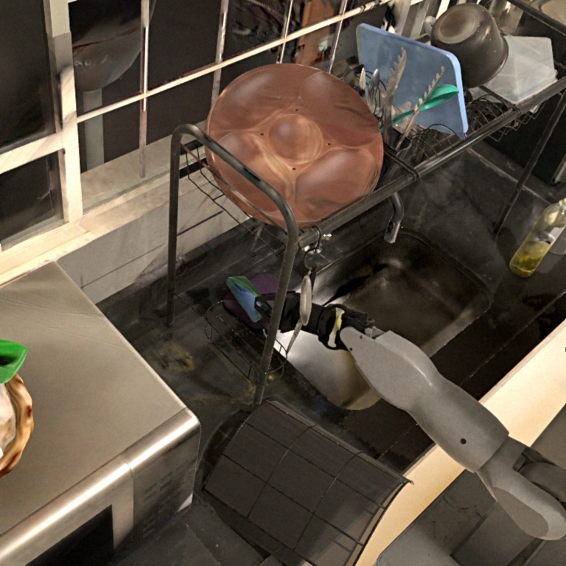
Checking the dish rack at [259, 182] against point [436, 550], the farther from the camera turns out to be point [436, 550].
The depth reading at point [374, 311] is 6 feet.
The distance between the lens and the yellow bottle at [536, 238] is 6 feet.
